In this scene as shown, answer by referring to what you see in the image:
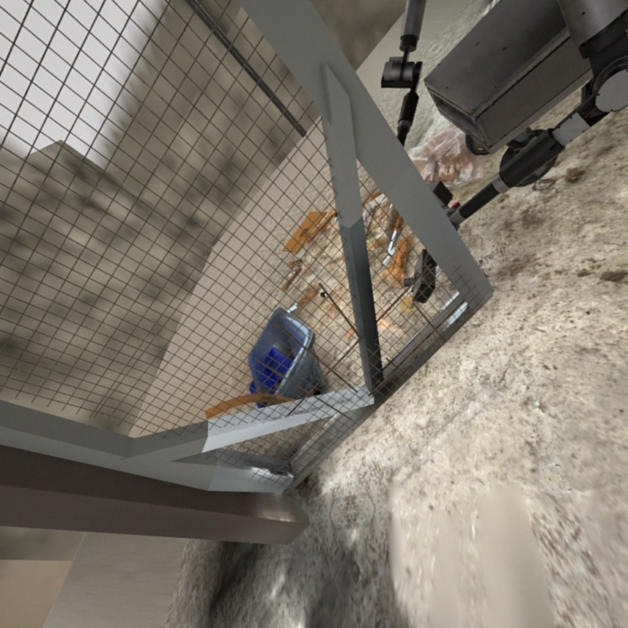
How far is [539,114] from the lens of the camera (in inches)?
29.19

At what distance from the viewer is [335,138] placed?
1.500ft

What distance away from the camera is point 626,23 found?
1.507 ft

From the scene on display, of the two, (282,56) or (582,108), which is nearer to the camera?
(282,56)

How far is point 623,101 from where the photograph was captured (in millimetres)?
479

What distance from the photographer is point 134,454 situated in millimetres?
600

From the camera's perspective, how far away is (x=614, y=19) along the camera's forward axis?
0.455 meters

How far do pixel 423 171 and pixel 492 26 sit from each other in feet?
1.480

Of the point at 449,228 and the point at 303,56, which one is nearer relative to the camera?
the point at 303,56

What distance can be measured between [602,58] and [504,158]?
0.418 meters

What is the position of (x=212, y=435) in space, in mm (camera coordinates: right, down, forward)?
(-239, 298, 638)

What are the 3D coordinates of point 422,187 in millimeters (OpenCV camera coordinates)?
(207, -230, 541)

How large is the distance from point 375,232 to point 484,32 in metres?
0.748

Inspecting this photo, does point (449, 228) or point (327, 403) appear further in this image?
point (327, 403)

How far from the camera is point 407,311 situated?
3.382 ft

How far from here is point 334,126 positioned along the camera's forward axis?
0.450 m

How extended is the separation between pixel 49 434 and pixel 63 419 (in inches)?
1.68
